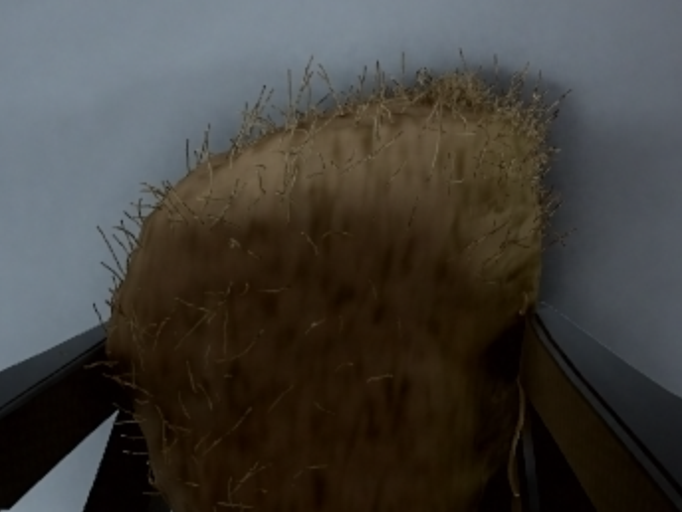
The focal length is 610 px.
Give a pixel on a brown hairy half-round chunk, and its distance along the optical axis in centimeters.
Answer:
[334, 366], 7.2 centimeters

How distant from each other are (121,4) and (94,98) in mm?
19

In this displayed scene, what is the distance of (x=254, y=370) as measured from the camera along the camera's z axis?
0.223 feet

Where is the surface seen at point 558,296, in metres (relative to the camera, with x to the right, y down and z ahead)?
(0.037, 0.007, 0.099)

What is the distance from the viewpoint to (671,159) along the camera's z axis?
3.79 inches

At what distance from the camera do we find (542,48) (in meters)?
0.10

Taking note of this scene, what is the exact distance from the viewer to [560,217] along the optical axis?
3.88 inches

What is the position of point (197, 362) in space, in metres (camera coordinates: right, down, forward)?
(-0.016, 0.012, 0.067)

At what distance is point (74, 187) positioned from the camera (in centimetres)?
10.9

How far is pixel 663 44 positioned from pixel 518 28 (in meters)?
0.03

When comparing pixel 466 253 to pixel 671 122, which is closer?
pixel 466 253

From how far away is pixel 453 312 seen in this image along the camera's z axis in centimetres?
7.6

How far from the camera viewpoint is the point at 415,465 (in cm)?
7.4

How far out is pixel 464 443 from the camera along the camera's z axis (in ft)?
0.25

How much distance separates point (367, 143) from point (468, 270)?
0.066 ft

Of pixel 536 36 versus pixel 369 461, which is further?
pixel 536 36

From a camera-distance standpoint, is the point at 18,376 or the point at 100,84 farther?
the point at 100,84
